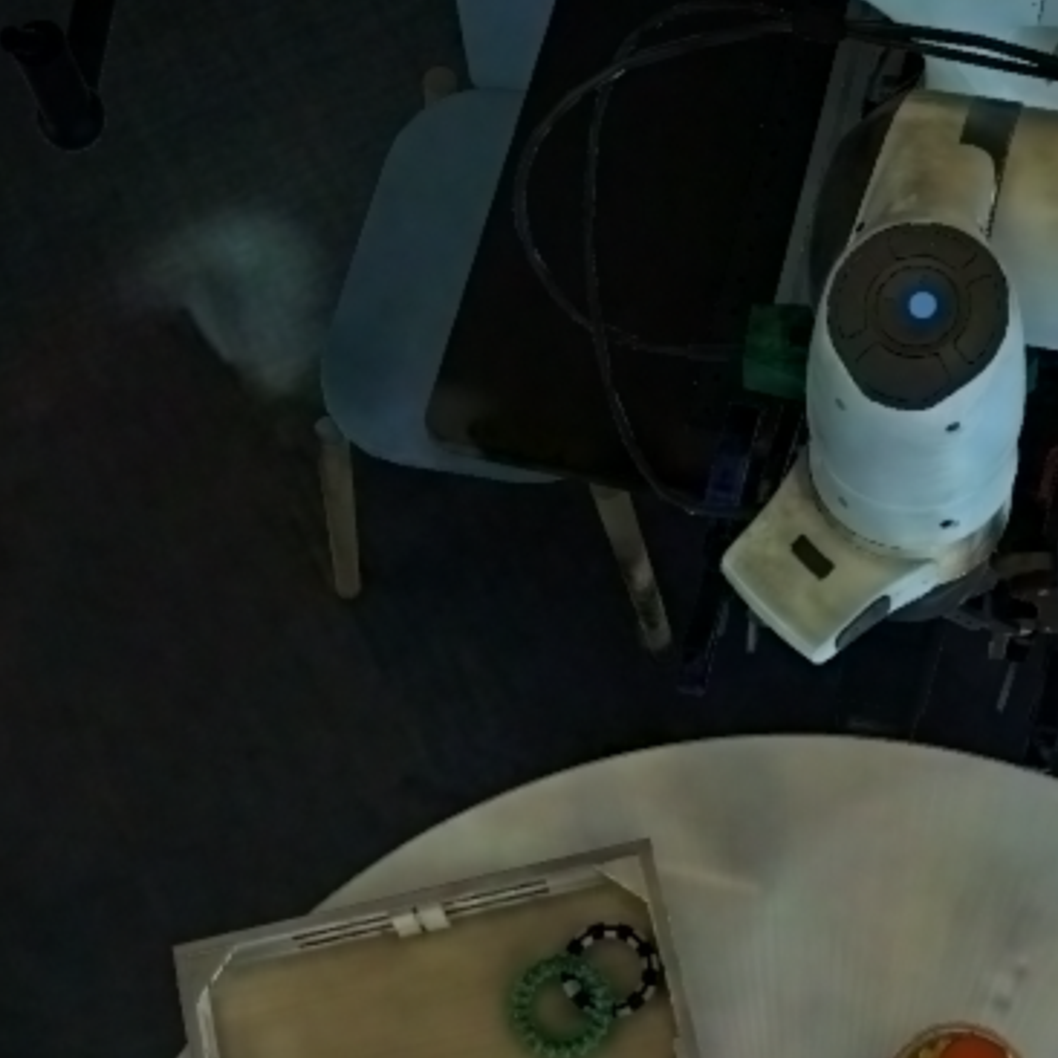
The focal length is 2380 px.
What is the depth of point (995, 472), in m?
0.962
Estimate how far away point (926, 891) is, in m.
1.484
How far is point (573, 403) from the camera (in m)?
1.602
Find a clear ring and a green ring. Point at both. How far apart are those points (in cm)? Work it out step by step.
Clear ring: pixel (909, 1050), depth ~ 132.6 cm
Green ring: pixel (596, 1033), depth ~ 145.5 cm
Difference across the image ~ 16.8 cm
Depth difference = 145.5 - 132.6 = 12.9 cm
Distance = sqrt(difference across the image**2 + depth difference**2) = sqrt(16.8**2 + 12.9**2) = 21.2 cm
